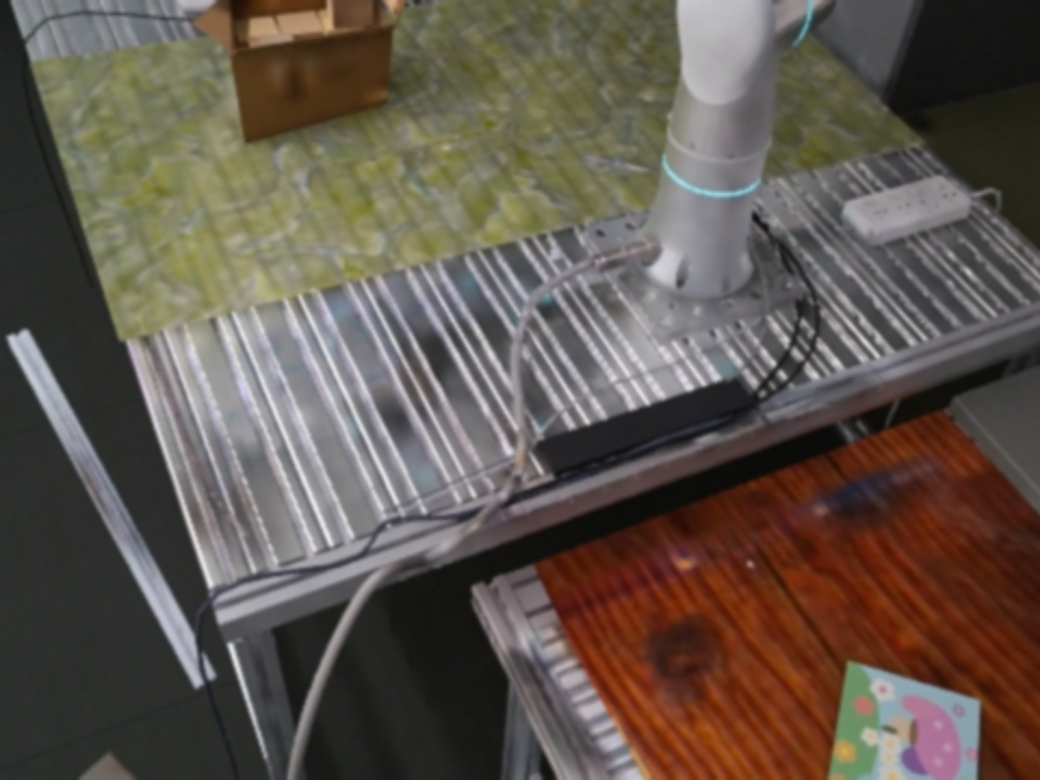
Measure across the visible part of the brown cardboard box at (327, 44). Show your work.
Actual size ≈ 23.3 cm
Edge pixels: (232, 72), (398, 25)
Size in the image = √((398 - 232)² + (72 - 25)²) = 173 px
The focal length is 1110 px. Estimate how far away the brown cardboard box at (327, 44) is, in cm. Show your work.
Depth = focal length · actual size / size in the image = 1110 · 23.3 / 173 = 149.5 cm
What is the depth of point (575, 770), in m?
1.128
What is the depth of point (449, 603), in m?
1.972
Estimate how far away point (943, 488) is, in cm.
142.7
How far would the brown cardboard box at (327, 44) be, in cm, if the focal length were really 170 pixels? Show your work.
Depth = focal length · actual size / size in the image = 170 · 23.3 / 173 = 22.9 cm
